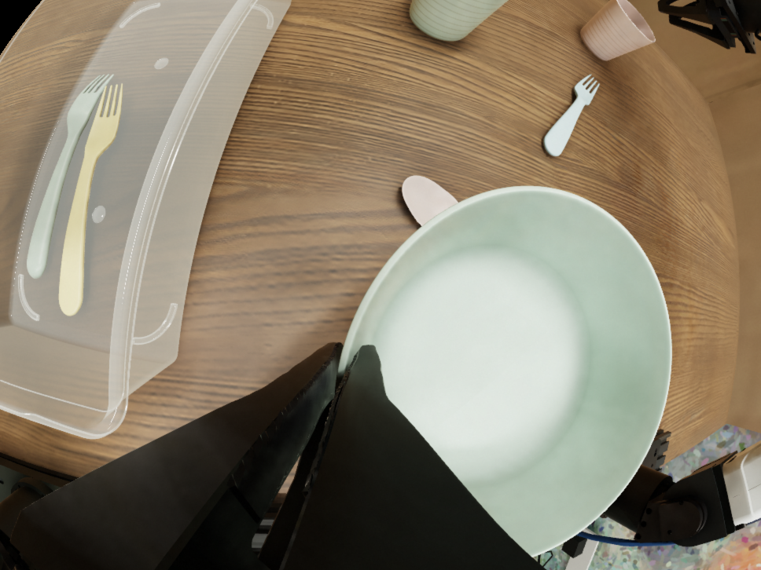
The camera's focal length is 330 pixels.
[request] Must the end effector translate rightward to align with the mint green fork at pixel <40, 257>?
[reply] no
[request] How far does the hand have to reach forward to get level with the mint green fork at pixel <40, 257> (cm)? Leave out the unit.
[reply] 5.3
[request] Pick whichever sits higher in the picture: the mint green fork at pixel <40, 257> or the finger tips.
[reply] the mint green fork at pixel <40, 257>
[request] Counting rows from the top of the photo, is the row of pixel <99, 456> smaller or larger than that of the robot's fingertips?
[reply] larger
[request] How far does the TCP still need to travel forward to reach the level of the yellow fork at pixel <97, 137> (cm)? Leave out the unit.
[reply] 10.6
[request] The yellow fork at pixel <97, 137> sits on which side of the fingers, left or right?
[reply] left
